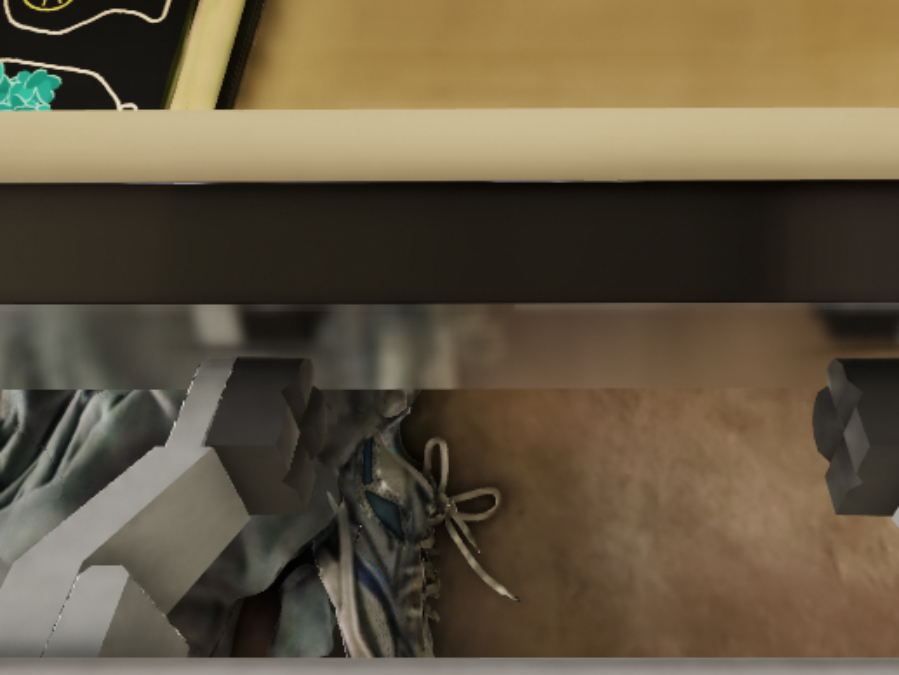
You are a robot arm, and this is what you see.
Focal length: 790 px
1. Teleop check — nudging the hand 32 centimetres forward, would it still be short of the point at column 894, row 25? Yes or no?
No.
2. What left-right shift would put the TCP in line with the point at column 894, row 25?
Right: 9.5 centimetres.
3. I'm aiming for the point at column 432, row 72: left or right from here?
Left.
